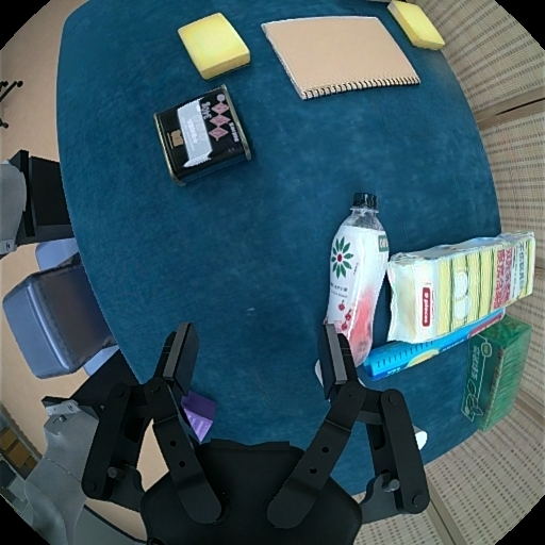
Estimate depth: the green box @ (497, 399).
(A) 27cm
(B) 11cm
(C) 17cm
(D) 7cm
(A) 27cm
distance camera the black meat tin @ (217, 130)
(A) 22cm
(B) 5cm
(C) 11cm
(A) 22cm
Is the point at (461, 228) more than 20cm from where the picture was taken?
(A) No
(B) Yes
(B) Yes
Is it more than 17cm from the camera to the drink bottle @ (356, 297)?
(A) Yes
(B) No
(A) Yes
The black meat tin @ (217, 130) is how far from the drink bottle @ (356, 297)?
(A) 47cm
(B) 93cm
(C) 23cm
(D) 12cm
(C) 23cm
What's the 3D distance the brown spiral notebook @ (321, 50) to the point at (461, 228)?
(A) 72cm
(B) 34cm
(C) 152cm
(B) 34cm
